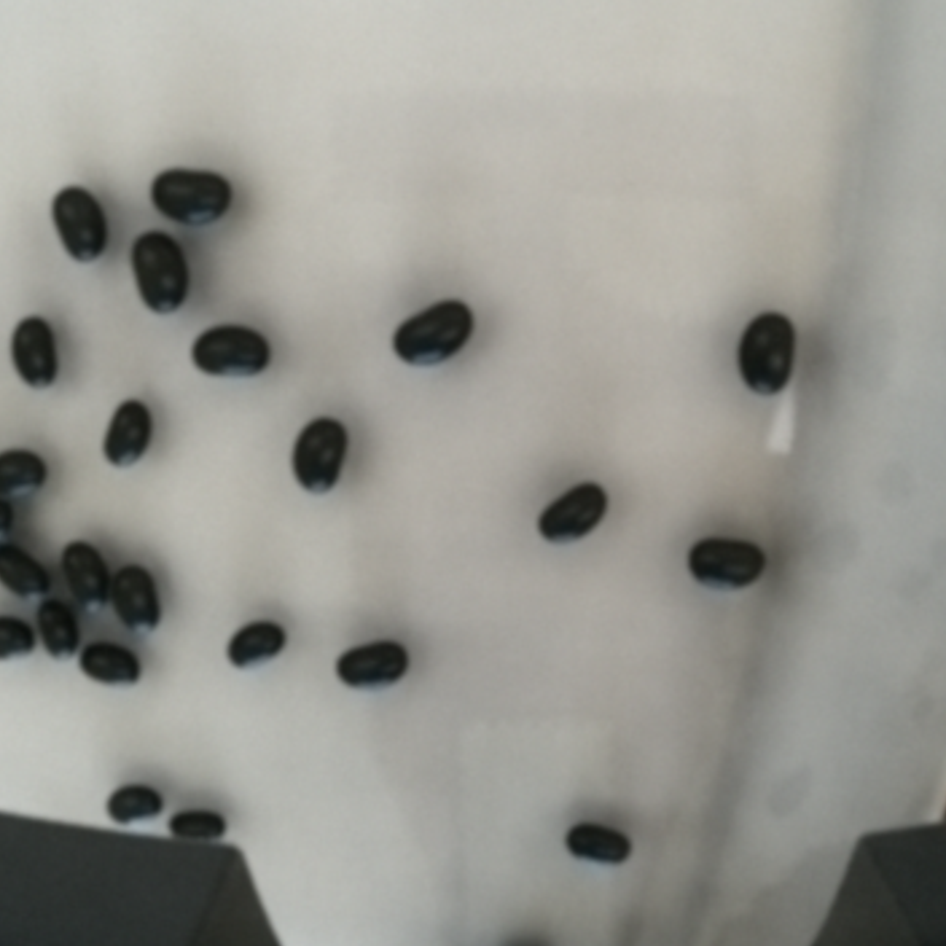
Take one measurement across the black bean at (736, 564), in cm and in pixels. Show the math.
Real span ≈ 1.0 cm
Opposite edges: (685, 559), (765, 568)
Span in the image = √((765 - 685)² + (568 - 559)²) = 81 px
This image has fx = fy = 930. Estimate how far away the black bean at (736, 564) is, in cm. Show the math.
Depth = focal length · real span / span in the image = 930 · 1.0 / 81 = 11.5 cm
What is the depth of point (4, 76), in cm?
9.9
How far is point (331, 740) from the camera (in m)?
0.121
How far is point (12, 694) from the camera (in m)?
0.119
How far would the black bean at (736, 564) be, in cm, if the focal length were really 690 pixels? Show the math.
Depth = focal length · real span / span in the image = 690 · 1.0 / 81 = 8.5 cm
